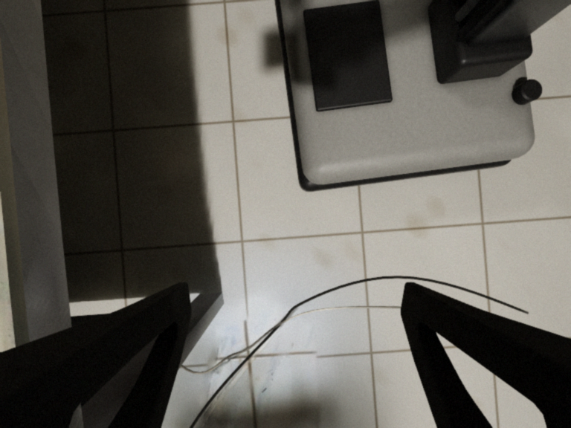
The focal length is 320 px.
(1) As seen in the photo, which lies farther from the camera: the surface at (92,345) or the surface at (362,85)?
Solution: the surface at (362,85)
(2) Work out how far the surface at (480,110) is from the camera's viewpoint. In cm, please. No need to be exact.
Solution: 62 cm
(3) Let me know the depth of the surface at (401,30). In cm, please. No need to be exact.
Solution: 62 cm
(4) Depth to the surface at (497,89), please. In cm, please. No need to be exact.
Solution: 62 cm
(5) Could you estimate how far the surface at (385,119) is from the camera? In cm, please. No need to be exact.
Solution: 62 cm
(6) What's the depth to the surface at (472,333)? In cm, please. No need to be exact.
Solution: 7 cm
